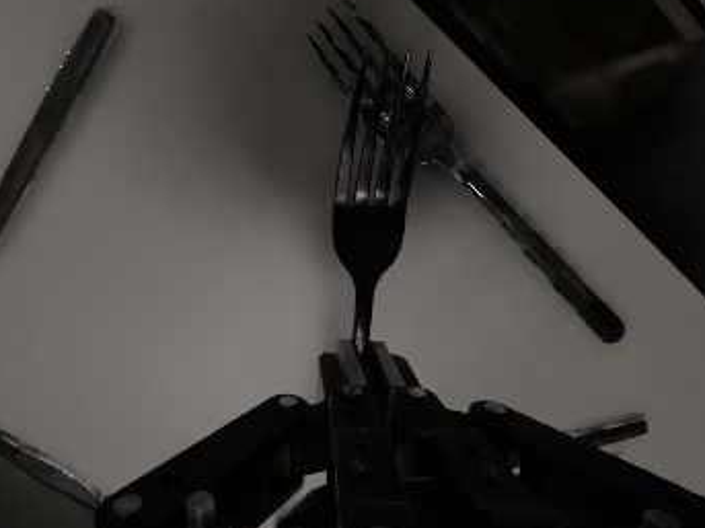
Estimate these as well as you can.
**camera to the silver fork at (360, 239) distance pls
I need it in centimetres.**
Somewhere near 15.7 centimetres.

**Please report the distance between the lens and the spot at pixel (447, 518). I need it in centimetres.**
I'd estimate 8.0 centimetres.

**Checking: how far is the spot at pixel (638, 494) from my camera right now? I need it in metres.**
Estimated at 0.094 metres.

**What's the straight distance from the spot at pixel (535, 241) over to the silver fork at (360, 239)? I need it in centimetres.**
The distance is about 10.1 centimetres.

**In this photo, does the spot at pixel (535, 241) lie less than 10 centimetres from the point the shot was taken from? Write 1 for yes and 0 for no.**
0

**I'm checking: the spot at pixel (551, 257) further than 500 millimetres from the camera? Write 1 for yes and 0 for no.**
0

